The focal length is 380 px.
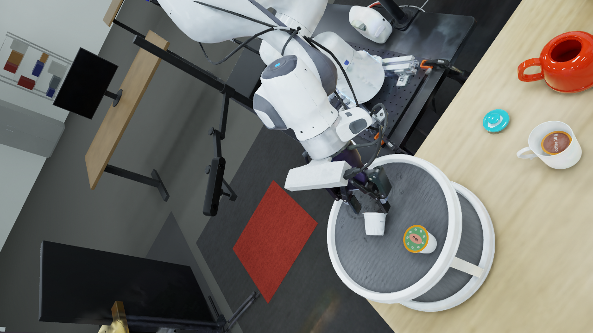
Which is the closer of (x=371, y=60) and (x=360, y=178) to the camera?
(x=360, y=178)

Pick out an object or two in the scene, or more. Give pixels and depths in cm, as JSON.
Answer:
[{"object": "red kettle", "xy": [568, 58], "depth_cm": 80.2}, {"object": "upright coffee pod", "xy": [413, 235], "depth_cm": 68.0}, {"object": "white mug", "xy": [566, 160], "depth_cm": 70.8}, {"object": "white rounded gadget", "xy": [371, 21], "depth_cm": 128.8}, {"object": "teal kettle lid", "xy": [491, 120], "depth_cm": 85.6}]

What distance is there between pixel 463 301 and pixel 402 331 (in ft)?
0.533

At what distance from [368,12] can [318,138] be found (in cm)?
85.2

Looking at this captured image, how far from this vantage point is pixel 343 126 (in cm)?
65.7

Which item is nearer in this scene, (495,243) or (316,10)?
(495,243)

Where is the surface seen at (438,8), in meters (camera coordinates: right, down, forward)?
(0.816, -0.912, 2.185)

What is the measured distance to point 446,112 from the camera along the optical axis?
97.7 cm

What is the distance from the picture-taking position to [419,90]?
116.5cm

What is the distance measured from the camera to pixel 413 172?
2.549 ft

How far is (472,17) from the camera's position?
3.662ft

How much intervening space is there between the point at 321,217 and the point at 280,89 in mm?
1749

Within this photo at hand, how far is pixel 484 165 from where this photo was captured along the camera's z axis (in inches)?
33.78

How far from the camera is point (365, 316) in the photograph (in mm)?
1871

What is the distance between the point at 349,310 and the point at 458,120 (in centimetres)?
132.6

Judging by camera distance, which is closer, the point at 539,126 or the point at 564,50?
the point at 539,126

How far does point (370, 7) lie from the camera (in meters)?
1.451

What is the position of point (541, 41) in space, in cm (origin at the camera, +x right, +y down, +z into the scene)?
(55.6, -28.4, 86.1)
